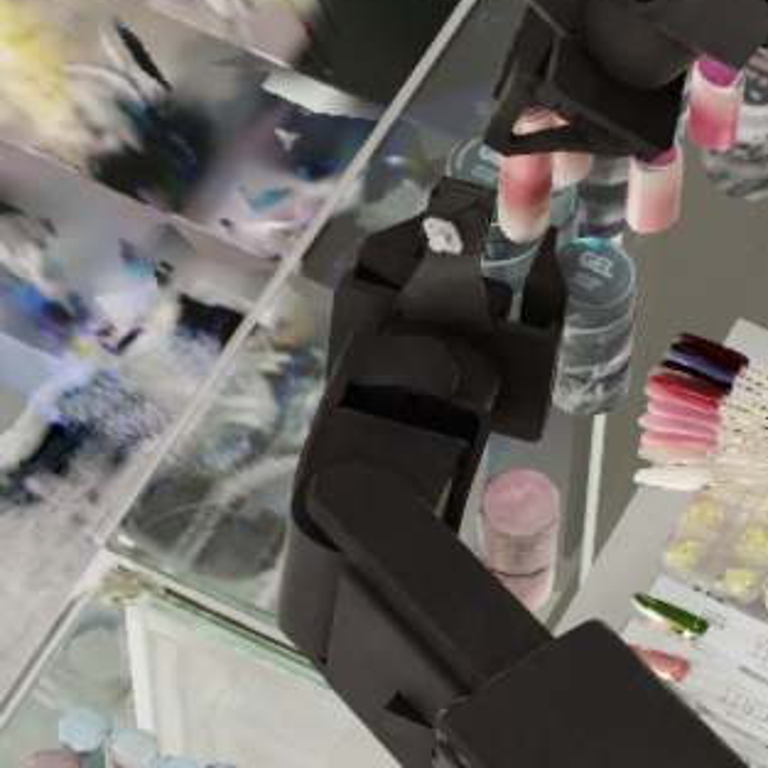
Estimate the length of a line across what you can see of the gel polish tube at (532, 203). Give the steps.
True span ~ 2.5 cm
Endpoints: (498, 203), (552, 203)
Span in pixels = 552 - 498 = 54 px
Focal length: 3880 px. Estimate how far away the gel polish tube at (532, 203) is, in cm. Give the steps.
Depth = focal length * true span / span in pixels = 3880 * 2.5 / 54 = 179.6 cm
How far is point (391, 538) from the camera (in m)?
1.58
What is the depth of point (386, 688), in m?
1.56
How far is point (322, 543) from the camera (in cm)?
158.5
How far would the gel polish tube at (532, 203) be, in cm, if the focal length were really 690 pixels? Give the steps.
Depth = focal length * true span / span in pixels = 690 * 2.5 / 54 = 31.9 cm
